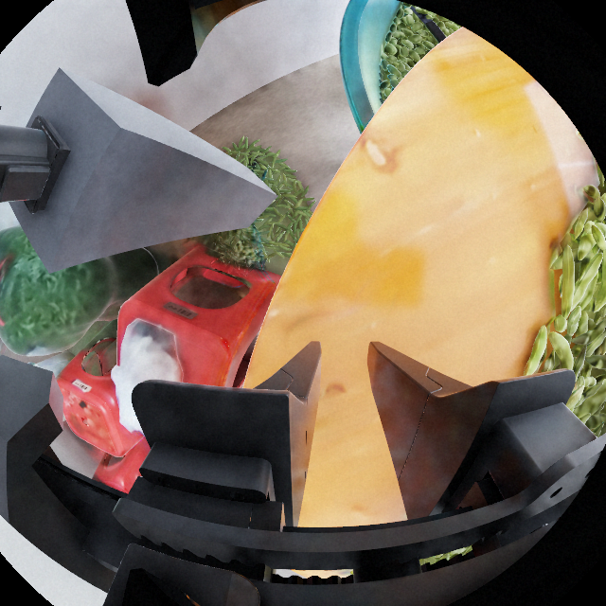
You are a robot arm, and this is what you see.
fingers to the loose pod at x=537, y=357 forward along the approach axis	3.1 centimetres
the loose pod at x=537, y=357 left-right offset from the fingertips	right 15.8 centimetres
the spot at x=196, y=196 lateral displacement from the fingertips	left 17.1 centimetres
the spot at x=181, y=224 distance to camera	36.7 centimetres
